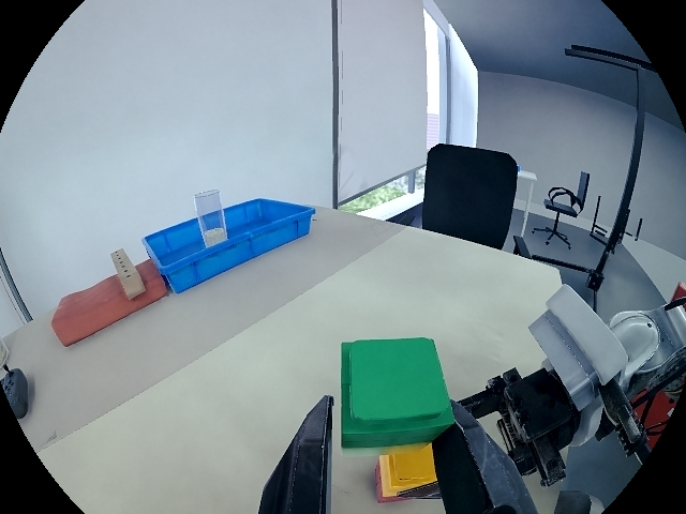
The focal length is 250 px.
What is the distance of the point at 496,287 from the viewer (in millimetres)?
377

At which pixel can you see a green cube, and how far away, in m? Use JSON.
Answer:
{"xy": [405, 401], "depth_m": 0.057}

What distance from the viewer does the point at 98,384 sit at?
180 millimetres

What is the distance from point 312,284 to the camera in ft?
1.33

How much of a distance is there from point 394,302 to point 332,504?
0.906 ft

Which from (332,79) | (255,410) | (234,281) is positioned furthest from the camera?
(332,79)

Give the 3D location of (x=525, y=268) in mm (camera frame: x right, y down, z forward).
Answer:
(383, 24, 430)

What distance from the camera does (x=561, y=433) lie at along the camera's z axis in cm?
7.1

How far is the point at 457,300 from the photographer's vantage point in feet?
1.16

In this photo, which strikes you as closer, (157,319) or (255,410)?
(255,410)

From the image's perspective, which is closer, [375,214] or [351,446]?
[351,446]

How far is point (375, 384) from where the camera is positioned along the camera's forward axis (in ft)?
0.20

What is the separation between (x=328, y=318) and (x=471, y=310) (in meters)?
0.21

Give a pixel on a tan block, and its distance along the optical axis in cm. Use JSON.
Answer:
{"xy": [134, 282], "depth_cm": 28.3}

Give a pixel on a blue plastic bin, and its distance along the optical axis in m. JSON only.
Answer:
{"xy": [287, 224], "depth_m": 0.520}

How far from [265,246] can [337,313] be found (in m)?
0.24

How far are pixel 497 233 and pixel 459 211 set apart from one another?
0.751ft

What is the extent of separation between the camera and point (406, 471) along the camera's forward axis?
0.09 metres

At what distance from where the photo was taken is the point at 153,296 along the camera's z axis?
0.34 m

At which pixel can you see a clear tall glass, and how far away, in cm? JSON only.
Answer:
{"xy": [208, 221], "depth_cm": 47.8}

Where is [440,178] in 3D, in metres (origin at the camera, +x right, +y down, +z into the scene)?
(0.491, -0.399, 1.166)
